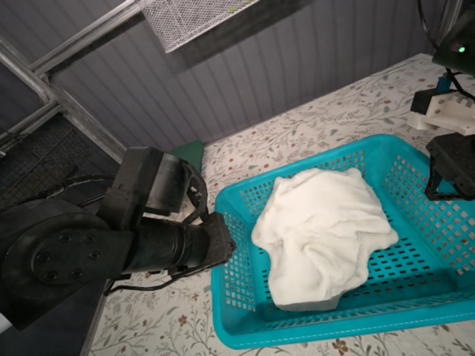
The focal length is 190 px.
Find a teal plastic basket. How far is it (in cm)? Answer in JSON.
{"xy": [437, 301], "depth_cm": 20.5}
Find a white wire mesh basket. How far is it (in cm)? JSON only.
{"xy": [244, 7], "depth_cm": 42.7}
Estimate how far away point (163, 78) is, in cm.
63.1
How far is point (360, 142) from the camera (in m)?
0.340
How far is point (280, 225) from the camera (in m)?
0.319
